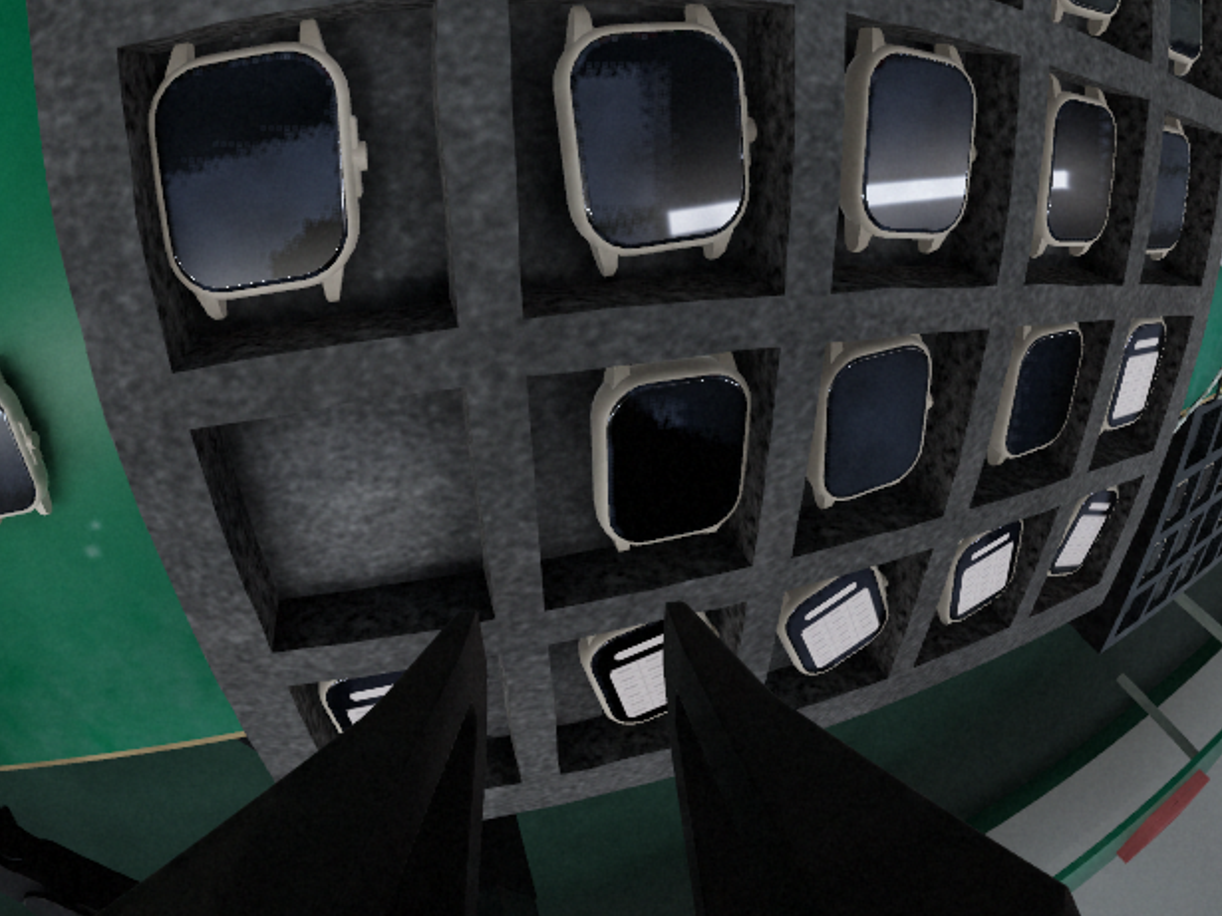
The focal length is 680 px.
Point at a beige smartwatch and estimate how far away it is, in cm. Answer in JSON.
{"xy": [662, 485], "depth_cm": 16.2}
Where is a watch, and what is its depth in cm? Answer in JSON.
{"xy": [899, 114], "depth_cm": 13.1}
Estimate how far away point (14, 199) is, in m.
0.14
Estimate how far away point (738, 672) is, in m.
0.08
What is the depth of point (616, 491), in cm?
15.9
